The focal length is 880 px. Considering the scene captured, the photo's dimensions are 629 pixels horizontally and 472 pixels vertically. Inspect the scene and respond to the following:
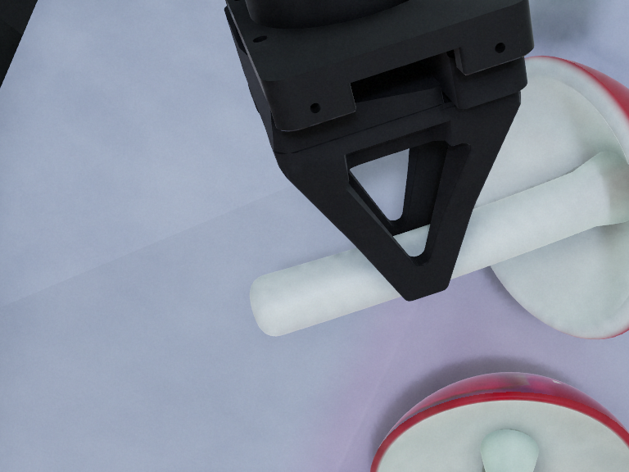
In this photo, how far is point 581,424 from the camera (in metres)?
0.32

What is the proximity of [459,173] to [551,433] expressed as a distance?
0.438 ft

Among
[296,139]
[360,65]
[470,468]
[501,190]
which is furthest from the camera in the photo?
[470,468]

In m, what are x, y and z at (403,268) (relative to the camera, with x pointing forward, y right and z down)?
(0.274, 0.028, 0.010)

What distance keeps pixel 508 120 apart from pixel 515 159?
84 millimetres

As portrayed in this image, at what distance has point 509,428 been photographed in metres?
0.34

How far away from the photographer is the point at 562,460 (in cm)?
34.0

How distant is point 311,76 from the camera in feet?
0.65

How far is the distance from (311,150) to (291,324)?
0.08 m

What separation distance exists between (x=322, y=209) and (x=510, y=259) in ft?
0.35

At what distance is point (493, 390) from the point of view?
1.007 ft

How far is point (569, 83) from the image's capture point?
267 mm

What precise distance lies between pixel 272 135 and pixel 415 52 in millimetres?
46

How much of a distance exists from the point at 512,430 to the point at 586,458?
0.03 metres

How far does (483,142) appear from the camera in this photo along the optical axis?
0.797 feet

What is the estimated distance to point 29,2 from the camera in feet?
3.26

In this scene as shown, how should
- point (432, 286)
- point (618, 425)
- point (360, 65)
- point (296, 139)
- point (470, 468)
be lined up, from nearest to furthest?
point (360, 65)
point (296, 139)
point (432, 286)
point (618, 425)
point (470, 468)

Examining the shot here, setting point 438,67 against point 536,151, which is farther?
point 536,151

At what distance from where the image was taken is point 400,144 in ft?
0.80

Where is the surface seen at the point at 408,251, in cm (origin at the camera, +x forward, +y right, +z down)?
(28.2, 3.0, 0.5)

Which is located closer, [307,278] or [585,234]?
[307,278]

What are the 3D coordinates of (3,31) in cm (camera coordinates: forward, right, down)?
(51.1, -18.2, -12.0)

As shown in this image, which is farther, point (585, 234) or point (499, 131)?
point (585, 234)
